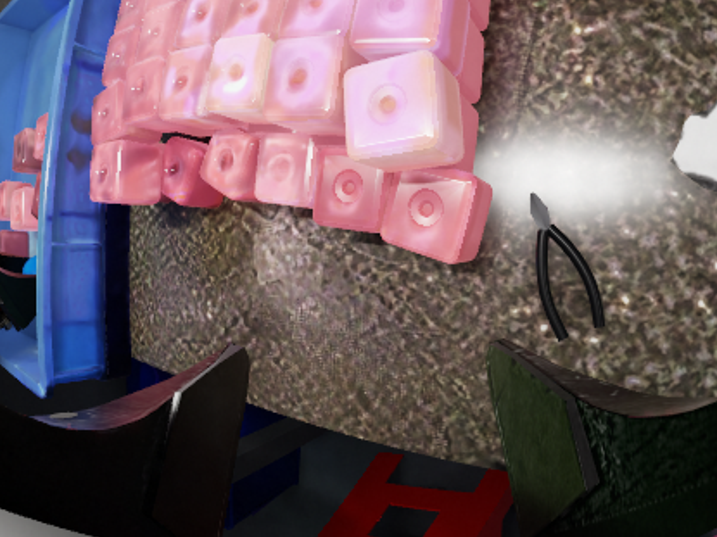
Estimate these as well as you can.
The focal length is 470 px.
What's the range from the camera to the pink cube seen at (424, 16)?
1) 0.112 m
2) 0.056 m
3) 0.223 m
3
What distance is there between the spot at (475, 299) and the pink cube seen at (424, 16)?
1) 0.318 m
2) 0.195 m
2
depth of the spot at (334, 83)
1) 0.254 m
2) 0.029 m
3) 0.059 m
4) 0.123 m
1
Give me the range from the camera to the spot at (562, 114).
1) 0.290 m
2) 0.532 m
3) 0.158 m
1
